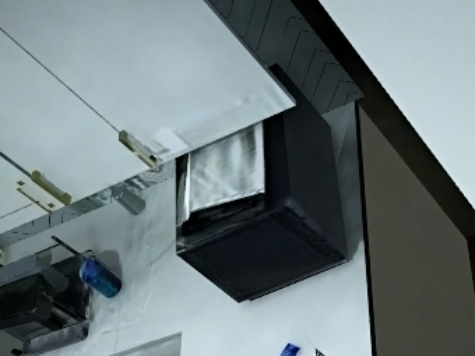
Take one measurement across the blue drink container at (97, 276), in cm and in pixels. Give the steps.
True size ≈ 15.3 cm
Edges: (82, 264), (118, 293)
Size in the image = √((118 - 82)² + (293 - 264)²) = 46 px
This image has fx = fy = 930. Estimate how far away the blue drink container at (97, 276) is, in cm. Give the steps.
Distance from the camera = focal length · true size / size in the image = 930 · 15.3 / 46 = 309.3 cm
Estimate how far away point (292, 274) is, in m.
2.648
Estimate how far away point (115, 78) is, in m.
2.413
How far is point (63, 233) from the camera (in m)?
3.437
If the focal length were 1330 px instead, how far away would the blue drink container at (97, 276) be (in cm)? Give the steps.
Distance from the camera = focal length · true size / size in the image = 1330 · 15.3 / 46 = 442.4 cm
